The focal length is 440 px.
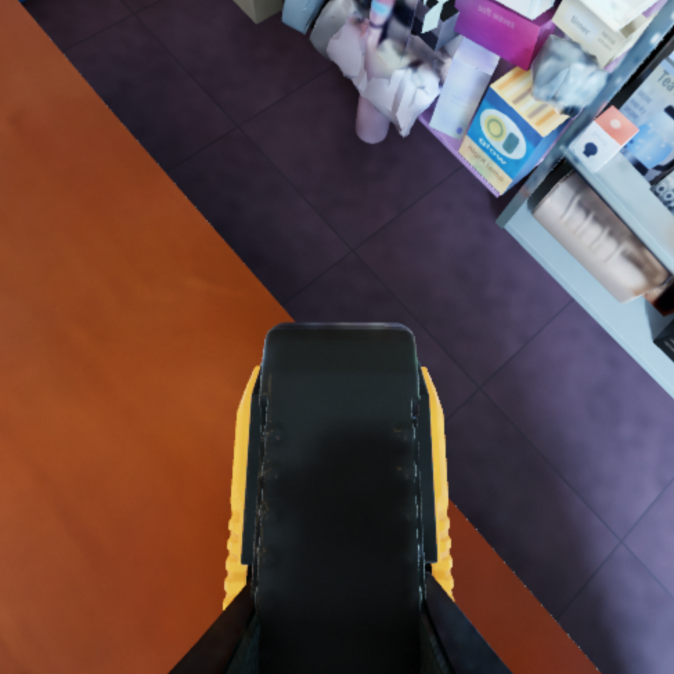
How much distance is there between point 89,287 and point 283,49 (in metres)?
1.67

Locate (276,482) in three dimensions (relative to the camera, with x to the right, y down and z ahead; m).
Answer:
(-0.010, 0.025, 0.076)

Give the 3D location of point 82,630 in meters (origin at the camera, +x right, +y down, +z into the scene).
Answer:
(-0.153, 0.177, 0.267)

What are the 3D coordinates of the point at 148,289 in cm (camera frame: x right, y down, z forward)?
(-13.6, -3.4, 32.6)

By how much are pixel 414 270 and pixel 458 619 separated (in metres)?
1.41

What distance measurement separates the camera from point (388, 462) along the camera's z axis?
7.7 cm

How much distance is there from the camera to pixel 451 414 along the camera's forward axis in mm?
1317

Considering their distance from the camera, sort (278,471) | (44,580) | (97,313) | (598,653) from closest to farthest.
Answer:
(278,471)
(44,580)
(97,313)
(598,653)

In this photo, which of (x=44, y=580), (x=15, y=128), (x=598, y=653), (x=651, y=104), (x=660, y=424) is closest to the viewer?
(x=44, y=580)

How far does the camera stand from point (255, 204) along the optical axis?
4.814 ft

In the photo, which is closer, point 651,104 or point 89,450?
point 89,450

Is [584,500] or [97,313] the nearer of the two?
[97,313]

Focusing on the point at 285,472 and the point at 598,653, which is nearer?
the point at 285,472

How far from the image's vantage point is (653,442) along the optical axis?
1.33 meters

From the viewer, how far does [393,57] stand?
1.22 m

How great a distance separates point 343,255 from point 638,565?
128.4 centimetres

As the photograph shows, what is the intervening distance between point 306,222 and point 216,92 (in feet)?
1.93

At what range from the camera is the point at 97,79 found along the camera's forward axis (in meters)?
1.56

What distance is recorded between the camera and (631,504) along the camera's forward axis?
1273 millimetres

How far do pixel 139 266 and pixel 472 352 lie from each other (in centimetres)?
119.7

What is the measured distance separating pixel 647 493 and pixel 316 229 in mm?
1320

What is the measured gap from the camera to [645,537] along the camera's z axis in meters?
1.25

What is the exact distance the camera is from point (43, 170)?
34.6cm
